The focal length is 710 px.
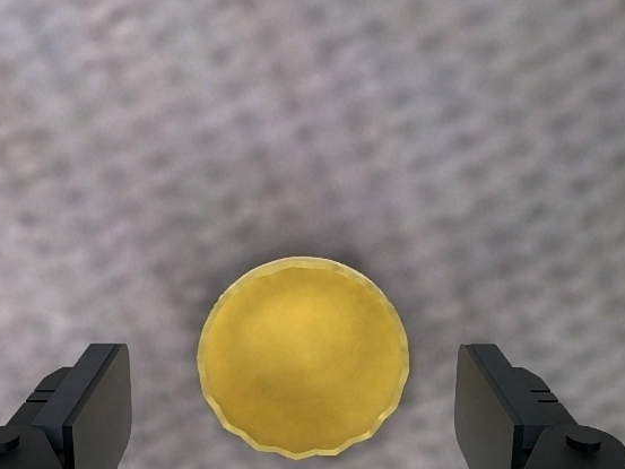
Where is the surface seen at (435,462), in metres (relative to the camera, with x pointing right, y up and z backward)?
(0.032, -0.060, -0.188)

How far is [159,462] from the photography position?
187mm

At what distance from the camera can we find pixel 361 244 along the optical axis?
17.4 centimetres

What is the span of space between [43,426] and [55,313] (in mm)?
70

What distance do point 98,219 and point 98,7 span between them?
0.049 meters

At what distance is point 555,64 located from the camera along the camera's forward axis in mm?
164

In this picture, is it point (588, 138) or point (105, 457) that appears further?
point (588, 138)

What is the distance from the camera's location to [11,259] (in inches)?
6.79

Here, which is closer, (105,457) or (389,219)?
(105,457)

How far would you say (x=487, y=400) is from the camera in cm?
12.8

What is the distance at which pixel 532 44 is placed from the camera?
16.3 cm

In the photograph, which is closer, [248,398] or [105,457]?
[105,457]

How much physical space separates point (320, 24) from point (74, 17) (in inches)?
2.19

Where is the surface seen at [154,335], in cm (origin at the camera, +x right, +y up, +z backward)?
(-4.0, -2.5, -17.8)

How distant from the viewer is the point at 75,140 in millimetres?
166

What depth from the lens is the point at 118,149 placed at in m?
0.167

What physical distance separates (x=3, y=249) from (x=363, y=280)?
88 mm
